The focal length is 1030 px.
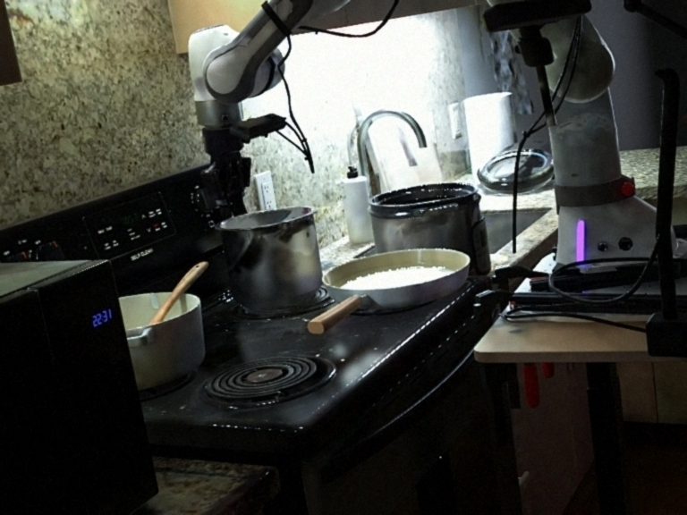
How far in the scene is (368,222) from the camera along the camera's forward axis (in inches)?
109.91

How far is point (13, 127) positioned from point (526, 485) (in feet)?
4.742

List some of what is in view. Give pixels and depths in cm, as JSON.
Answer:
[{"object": "steel pot", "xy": [276, 251], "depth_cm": 199.1}, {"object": "pan", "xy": [443, 268], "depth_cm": 208.4}]

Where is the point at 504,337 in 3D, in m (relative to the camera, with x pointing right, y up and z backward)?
(0.251, -0.125, -1.602)

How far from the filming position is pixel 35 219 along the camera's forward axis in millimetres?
1791

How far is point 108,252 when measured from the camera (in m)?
1.911

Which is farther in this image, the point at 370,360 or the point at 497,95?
the point at 497,95

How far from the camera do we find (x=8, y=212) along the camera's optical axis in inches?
72.75

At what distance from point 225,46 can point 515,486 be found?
3.522 feet

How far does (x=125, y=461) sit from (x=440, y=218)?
3.370 ft

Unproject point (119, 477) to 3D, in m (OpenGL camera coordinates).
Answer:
(-0.289, -0.285, -1.328)

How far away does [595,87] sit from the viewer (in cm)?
160.0

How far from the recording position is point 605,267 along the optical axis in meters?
1.696

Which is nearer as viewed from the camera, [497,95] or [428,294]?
[428,294]

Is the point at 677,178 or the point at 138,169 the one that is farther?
the point at 677,178

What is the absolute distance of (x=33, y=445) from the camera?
1.201 metres

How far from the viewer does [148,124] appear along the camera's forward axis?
2.195 meters

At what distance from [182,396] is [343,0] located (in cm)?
72.3
